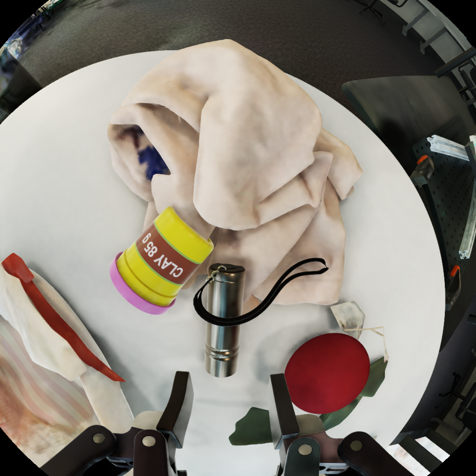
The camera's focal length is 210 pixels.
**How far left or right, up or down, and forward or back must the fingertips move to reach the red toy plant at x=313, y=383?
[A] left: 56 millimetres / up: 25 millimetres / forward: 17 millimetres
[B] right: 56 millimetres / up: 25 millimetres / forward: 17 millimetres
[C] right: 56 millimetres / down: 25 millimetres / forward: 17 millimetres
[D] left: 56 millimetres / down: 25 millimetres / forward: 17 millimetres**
[C] right: 56 millimetres / down: 25 millimetres / forward: 17 millimetres

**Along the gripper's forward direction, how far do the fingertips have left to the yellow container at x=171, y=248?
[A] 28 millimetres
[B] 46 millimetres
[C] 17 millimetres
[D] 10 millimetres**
[A] 28 millimetres

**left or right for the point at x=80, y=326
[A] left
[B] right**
[A] left

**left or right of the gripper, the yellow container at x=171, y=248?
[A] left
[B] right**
[A] left

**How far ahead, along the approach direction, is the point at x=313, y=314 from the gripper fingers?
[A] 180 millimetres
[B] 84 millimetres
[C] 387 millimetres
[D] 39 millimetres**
[B] 84 millimetres

